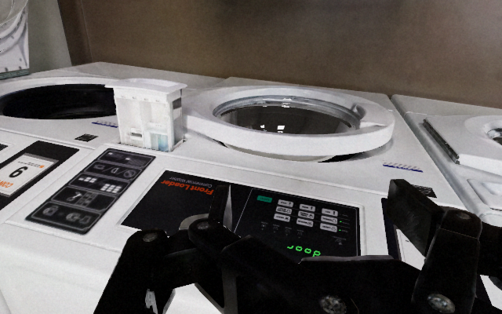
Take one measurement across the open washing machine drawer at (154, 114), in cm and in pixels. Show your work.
Physical size ≈ 13.1 cm
Edge pixels: (116, 111), (181, 117)
Size in pixels = √((181 - 116)² + (117 - 111)²) = 65 px
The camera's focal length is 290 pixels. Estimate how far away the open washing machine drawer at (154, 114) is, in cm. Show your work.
Distance from the camera = focal length × physical size / size in pixels = 290 × 13.1 / 65 = 58.4 cm
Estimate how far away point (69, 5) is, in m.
1.370
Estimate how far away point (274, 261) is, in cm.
8.3
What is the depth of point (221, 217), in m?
0.119
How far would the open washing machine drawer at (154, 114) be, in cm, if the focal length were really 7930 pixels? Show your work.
Distance from the camera = focal length × physical size / size in pixels = 7930 × 13.1 / 65 = 1598.2 cm
